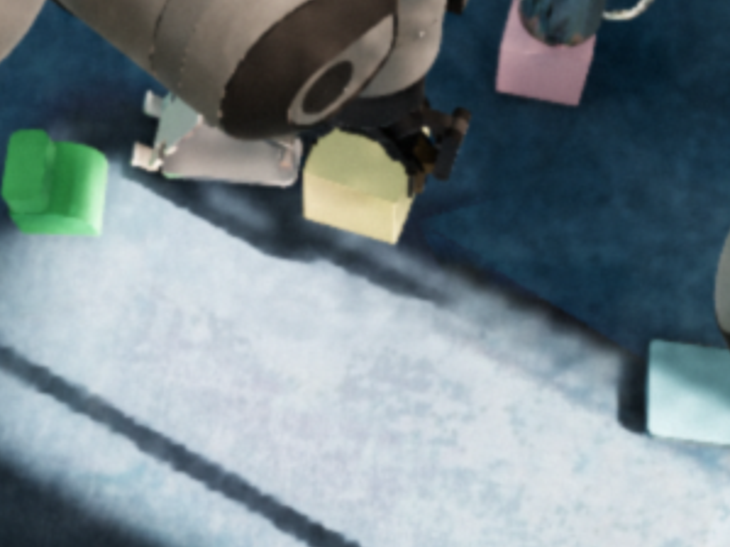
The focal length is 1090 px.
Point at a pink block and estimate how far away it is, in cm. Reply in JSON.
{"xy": [557, 69], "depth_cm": 89.1}
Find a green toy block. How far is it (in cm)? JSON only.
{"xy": [37, 177], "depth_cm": 82.3}
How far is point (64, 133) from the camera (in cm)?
90.8
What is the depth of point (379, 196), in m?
0.75
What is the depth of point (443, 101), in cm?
93.1
